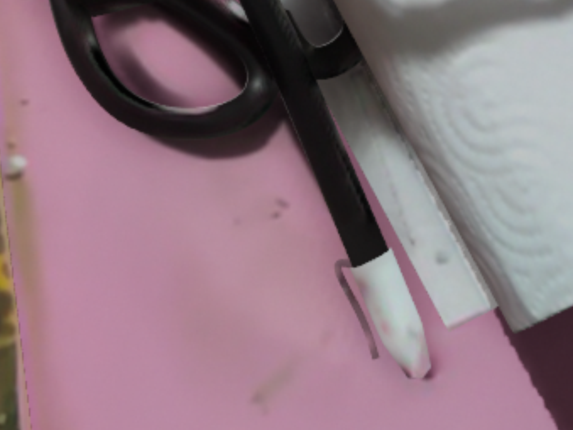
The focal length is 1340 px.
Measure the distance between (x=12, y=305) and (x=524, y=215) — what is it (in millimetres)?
144

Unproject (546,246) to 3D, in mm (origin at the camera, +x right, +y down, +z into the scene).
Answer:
(60, 7, 307)

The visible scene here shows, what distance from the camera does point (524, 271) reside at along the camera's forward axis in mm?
313

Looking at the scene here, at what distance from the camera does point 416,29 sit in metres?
0.317

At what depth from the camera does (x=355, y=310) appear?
35.7 centimetres

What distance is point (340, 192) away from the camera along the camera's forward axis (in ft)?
1.177

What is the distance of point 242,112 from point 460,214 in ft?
0.234

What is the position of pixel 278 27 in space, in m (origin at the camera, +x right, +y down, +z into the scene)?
(-0.002, -0.050, 0.362)

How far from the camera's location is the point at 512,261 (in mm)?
315

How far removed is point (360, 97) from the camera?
373 mm

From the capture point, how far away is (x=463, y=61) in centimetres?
31.1

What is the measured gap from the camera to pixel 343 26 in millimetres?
371

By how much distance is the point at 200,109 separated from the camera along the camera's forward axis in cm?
36.5

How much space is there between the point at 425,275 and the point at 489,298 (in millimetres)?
19

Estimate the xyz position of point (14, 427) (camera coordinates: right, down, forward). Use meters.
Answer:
(-0.074, 0.058, 0.361)
